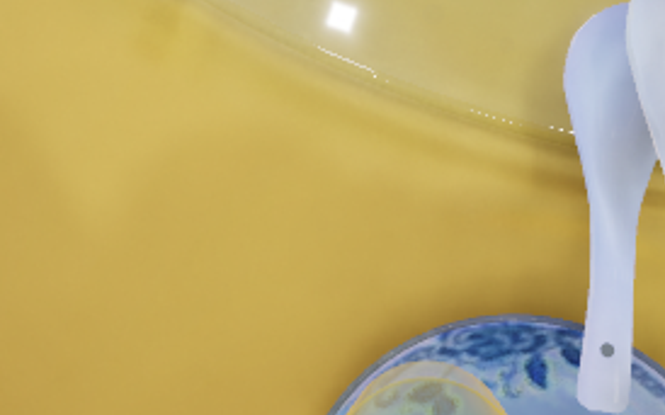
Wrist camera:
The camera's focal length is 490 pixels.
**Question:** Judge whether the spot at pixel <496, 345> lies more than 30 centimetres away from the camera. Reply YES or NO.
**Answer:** NO.

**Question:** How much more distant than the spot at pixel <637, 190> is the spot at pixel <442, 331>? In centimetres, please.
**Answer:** 3.1 centimetres.

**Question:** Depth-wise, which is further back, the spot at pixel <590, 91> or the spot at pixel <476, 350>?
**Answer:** The spot at pixel <476, 350>.

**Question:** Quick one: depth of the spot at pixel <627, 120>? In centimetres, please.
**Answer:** 15.1 centimetres.

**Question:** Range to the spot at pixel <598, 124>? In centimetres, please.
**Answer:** 15.3 centimetres.

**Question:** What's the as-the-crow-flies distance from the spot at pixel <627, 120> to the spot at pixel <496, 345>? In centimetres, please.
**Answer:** 9.5 centimetres.

